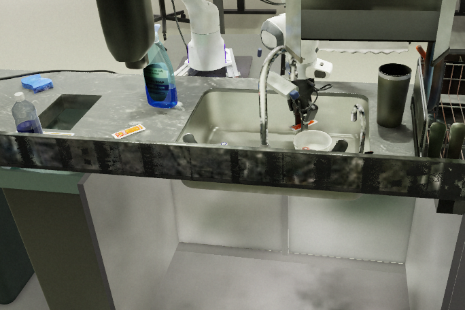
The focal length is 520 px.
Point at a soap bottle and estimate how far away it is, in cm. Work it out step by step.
Pixel: (26, 121)
Edges: (15, 121), (37, 115)
Size in pixels = sqrt((37 - 15)^2 + (121 - 115)^2) = 23 px
Actual size ≈ 5.7 cm
Depth = focal length * actual size / size in pixels = 520 * 5.7 / 23 = 128.9 cm
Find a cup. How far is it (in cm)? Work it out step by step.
Pixel: (395, 81)
Edges: (387, 127), (396, 63)
Size in pixels = sqrt((396 - 387)^2 + (127 - 63)^2) = 65 px
Actual size ≈ 17.8 cm
Depth = focal length * actual size / size in pixels = 520 * 17.8 / 65 = 142.4 cm
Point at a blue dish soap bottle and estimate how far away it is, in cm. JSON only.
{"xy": [158, 81], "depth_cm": 156.6}
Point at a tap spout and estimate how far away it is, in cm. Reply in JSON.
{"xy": [262, 98], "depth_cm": 119.2}
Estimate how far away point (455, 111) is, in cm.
150.4
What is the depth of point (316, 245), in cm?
208.9
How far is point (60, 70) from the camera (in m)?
1.90
